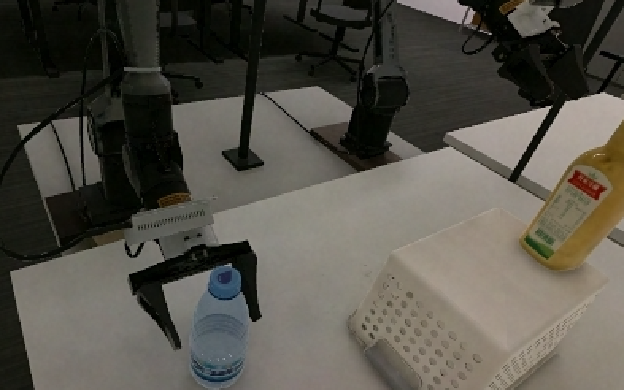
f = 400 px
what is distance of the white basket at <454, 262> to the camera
492 millimetres from the camera.
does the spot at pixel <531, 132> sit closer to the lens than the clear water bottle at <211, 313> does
nope
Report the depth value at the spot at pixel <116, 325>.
About 474 millimetres.
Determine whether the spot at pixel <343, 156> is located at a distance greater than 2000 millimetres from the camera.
nope
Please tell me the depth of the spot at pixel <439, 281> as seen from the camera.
Maybe 459 millimetres.
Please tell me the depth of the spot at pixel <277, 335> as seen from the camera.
About 520 millimetres.
